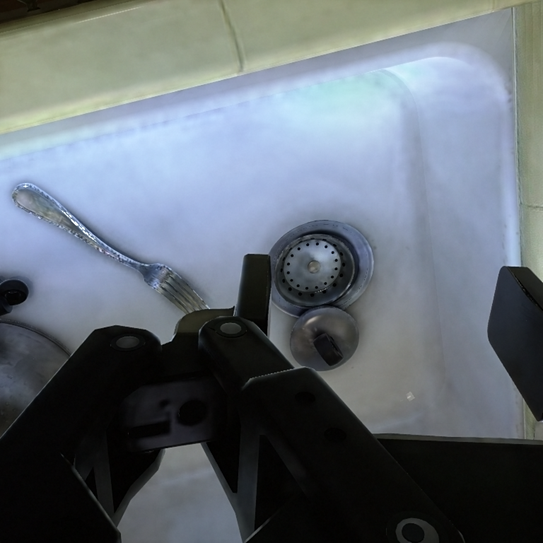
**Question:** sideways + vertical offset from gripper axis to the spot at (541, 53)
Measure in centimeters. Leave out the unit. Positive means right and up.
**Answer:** (+14.0, +3.2)

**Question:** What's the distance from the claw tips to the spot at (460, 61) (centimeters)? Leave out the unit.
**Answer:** 31.3

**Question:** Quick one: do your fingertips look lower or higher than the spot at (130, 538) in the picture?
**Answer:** higher

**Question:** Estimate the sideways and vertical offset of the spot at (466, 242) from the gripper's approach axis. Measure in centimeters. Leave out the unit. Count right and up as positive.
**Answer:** (+13.8, -13.3)

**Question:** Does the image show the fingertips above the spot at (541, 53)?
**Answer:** no

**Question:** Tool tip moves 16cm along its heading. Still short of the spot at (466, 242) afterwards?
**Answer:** yes

